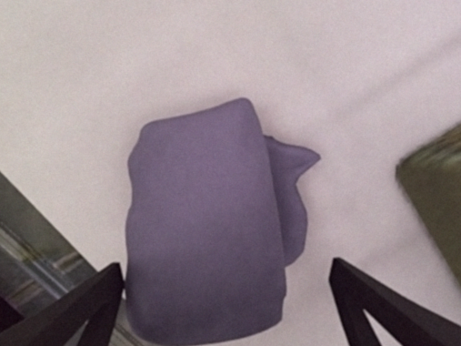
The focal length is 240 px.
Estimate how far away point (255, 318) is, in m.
0.10
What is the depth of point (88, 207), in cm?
14.8
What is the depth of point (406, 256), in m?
0.16
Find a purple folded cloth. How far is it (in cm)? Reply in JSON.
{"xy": [223, 176], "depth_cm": 9.3}
